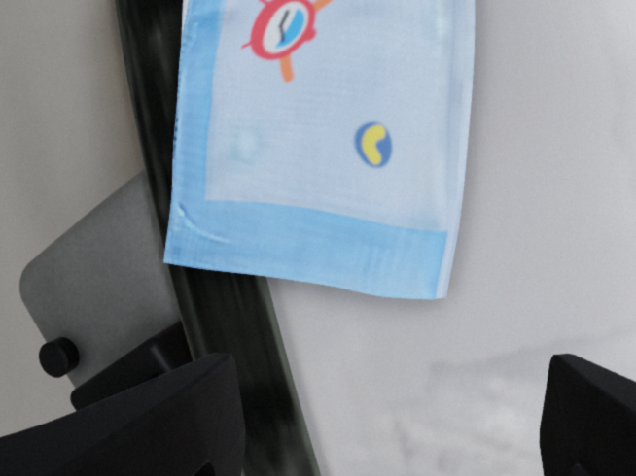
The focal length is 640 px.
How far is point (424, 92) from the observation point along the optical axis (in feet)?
0.82

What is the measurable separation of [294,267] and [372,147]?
2.36 inches

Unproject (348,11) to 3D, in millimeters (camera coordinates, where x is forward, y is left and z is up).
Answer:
(252, -11, 94)

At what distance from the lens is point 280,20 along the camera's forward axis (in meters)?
0.26

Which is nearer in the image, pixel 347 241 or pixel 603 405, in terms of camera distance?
pixel 603 405

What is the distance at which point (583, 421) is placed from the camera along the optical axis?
0.193 ft

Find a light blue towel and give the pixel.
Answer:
(286, 127)

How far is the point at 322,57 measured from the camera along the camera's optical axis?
257mm

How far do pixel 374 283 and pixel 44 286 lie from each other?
0.53 meters

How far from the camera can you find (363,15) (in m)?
0.25

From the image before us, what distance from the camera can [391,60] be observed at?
25.0cm

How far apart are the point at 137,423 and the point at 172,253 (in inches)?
9.50

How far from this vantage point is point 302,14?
0.846ft

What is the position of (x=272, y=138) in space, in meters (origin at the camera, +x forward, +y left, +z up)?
(0.265, 0.019, 0.042)

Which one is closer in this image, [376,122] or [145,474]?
[145,474]

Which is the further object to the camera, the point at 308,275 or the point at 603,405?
the point at 308,275

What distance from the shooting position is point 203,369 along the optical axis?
68mm

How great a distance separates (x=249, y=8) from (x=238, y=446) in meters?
0.22
